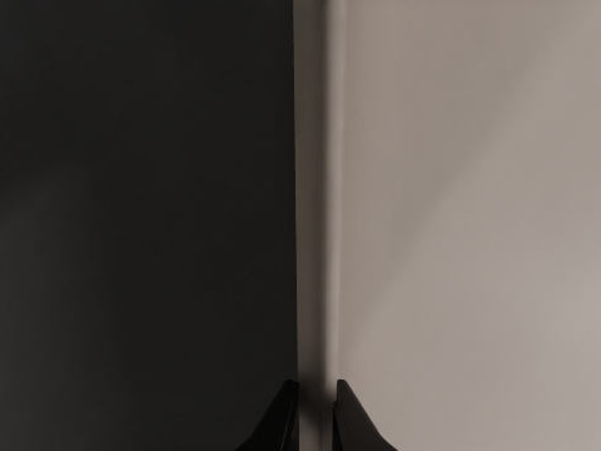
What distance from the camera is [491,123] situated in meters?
0.165

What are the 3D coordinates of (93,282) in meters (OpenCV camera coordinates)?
(-0.059, 0.016, 0.234)

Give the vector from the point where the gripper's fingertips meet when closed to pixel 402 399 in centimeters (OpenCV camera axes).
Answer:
(2.0, 0.4, 3.1)

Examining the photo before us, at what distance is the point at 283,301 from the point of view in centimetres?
26.6

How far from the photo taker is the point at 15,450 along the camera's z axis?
255 mm

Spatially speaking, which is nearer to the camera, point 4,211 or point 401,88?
point 401,88

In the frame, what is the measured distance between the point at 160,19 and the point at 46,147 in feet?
0.142

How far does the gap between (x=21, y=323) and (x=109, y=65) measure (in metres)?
0.080

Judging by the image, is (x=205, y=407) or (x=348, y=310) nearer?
(x=348, y=310)

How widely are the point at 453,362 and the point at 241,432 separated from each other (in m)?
0.116

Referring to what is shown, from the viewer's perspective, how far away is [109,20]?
0.196m

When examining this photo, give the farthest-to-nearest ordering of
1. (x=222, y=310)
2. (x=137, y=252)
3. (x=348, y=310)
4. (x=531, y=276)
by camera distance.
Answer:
(x=222, y=310)
(x=137, y=252)
(x=531, y=276)
(x=348, y=310)

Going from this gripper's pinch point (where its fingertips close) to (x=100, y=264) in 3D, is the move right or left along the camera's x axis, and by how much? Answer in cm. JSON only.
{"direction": "left", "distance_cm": 6.0}

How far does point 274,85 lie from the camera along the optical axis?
8.78 inches

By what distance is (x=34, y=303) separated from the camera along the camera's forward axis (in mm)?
230

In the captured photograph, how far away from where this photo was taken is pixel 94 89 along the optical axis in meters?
0.204

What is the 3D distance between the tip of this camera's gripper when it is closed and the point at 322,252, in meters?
0.045

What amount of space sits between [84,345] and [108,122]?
0.238 feet

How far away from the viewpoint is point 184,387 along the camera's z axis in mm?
269

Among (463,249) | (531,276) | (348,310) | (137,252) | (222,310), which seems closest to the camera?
(348,310)

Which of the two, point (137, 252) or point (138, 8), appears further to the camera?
point (137, 252)

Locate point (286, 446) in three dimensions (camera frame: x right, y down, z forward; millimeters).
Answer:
(-2, 34, 127)

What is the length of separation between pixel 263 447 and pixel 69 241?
0.385ft

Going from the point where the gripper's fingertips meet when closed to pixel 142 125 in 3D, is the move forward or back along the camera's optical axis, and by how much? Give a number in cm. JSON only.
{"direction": "forward", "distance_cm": 5.5}

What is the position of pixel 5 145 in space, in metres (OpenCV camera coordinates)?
(-0.073, -0.020, 0.203)

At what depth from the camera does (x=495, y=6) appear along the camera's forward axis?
0.148 meters

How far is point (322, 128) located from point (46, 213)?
0.124 m
